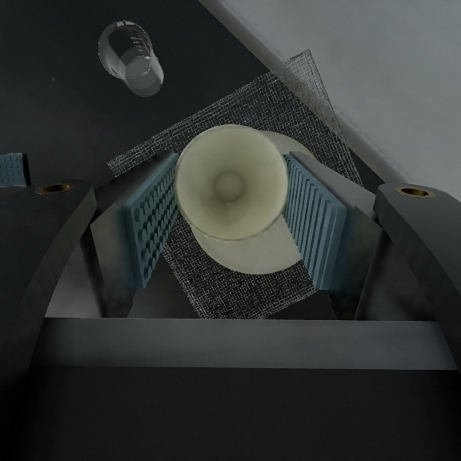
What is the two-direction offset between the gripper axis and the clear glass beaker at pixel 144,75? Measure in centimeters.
8.6 cm to the left, then 5.0 cm up.
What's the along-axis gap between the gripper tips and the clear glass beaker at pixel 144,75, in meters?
Roughly 0.199 m.
